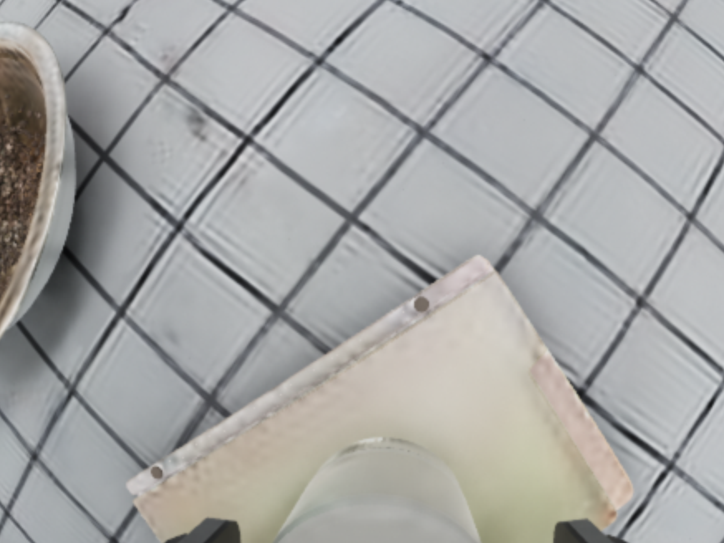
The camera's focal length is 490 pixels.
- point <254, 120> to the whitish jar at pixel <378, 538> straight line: 138 mm
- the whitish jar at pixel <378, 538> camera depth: 80 mm
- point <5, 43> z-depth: 135 mm
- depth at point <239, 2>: 171 mm
